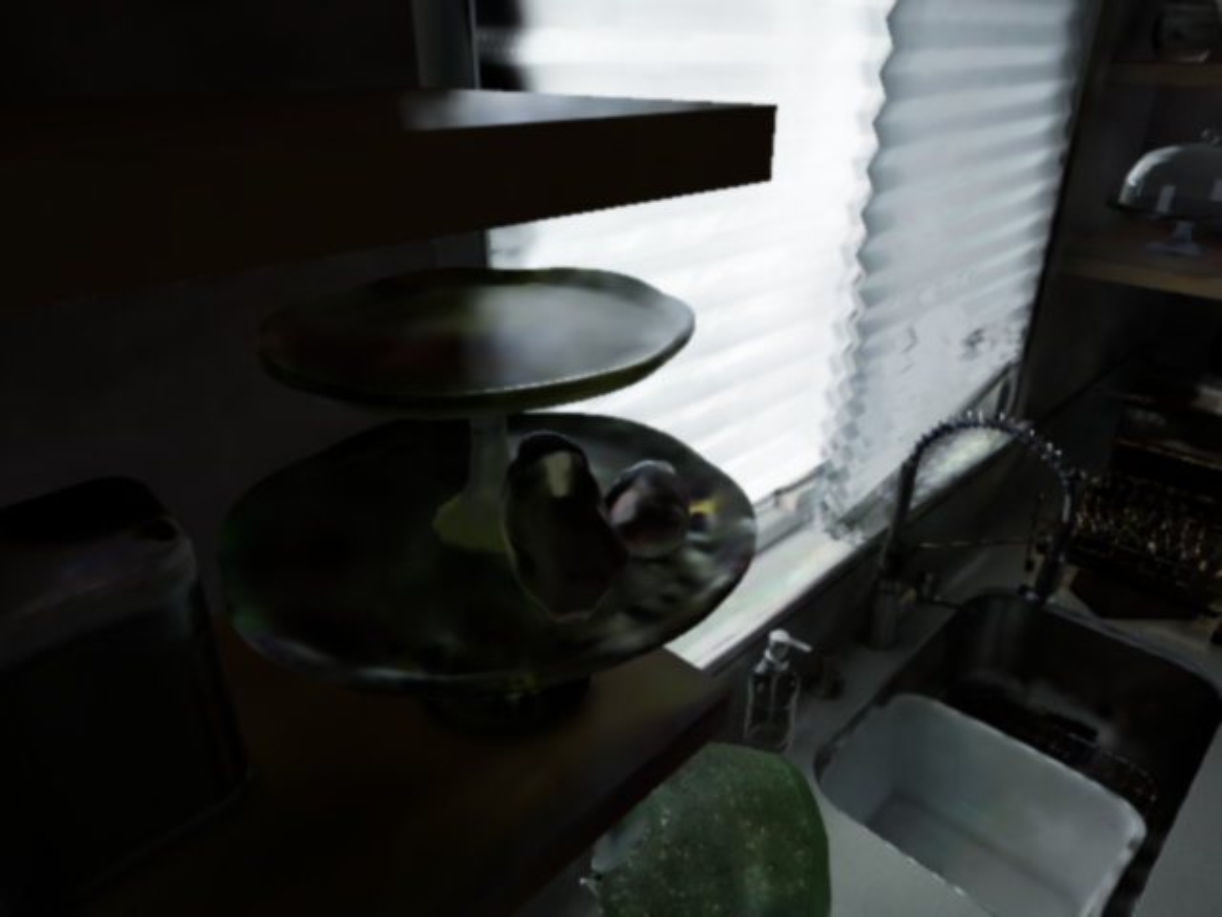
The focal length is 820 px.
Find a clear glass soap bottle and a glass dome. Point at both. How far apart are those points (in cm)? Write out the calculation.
Clear glass soap bottle: at (768, 702), depth ≈ 112.1 cm
Glass dome: at (1180, 167), depth ≈ 154.9 cm
Offset in the image plane ≈ 123.2 cm
Depth offset = 154.9 − 112.1 = 42.8 cm
Straight-line distance = √(offset in the image plane² + depth offset²) = √(123.2² + 42.8²) = 130.4 cm
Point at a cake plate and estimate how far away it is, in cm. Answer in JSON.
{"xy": [1173, 247], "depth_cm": 165.2}
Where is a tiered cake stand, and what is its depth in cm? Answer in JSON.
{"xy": [535, 318], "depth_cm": 46.0}
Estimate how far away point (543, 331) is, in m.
0.44
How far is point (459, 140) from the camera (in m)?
0.27
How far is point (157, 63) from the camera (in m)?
0.47
